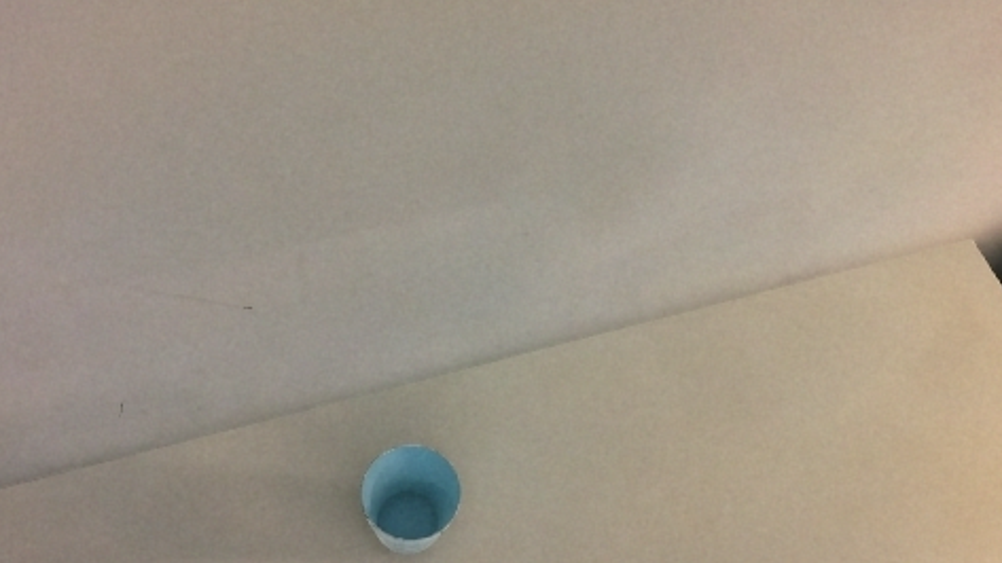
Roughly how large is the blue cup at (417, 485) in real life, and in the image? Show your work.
Physical size: about 8.0 cm
Edges: (372, 531), (446, 457)
Size in the image = sqrt((446 - 372)^2 + (531 - 457)^2) = 105 px
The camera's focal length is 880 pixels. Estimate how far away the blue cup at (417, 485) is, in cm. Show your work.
Depth = focal length * physical size / size in the image = 880 * 8.0 / 105 = 67.0 cm
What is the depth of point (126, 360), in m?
0.601
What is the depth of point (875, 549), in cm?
76.6
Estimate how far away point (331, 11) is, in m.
0.389
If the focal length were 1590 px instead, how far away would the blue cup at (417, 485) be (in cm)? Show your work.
Depth = focal length * physical size / size in the image = 1590 * 8.0 / 105 = 121.1 cm
